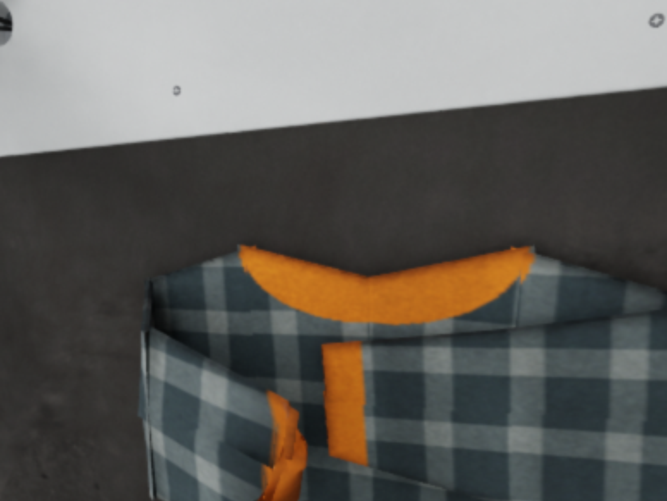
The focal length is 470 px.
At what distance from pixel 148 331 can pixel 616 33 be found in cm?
23.8

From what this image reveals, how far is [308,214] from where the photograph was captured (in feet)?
0.834

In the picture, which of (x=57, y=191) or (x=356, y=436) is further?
(x=57, y=191)

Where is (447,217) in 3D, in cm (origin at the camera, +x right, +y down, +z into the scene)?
(5.4, -1.5, 23.6)

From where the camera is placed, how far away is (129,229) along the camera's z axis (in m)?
0.286

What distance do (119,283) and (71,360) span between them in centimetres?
7.6

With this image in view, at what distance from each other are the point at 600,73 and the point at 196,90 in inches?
7.50

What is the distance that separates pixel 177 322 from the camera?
0.280 metres

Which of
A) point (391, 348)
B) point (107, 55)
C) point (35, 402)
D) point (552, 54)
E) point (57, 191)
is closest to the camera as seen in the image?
point (552, 54)

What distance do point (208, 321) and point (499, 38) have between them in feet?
0.668

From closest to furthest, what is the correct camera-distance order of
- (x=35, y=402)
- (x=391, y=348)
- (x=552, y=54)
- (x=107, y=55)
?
(x=552, y=54) < (x=391, y=348) < (x=107, y=55) < (x=35, y=402)

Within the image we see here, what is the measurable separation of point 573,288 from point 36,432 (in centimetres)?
37.3

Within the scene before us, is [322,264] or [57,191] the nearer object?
[322,264]

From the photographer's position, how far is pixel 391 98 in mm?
234

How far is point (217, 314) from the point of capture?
0.272 m

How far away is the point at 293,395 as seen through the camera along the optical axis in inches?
10.48

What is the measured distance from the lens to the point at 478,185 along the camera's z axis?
0.230m

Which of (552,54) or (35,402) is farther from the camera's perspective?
(35,402)

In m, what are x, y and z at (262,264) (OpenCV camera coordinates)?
(-0.040, 0.008, 0.260)

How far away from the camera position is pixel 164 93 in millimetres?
265

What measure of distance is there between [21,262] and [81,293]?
54 millimetres

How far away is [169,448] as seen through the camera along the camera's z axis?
218 mm

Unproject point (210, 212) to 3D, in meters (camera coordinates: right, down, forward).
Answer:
(-0.071, -0.021, 0.270)
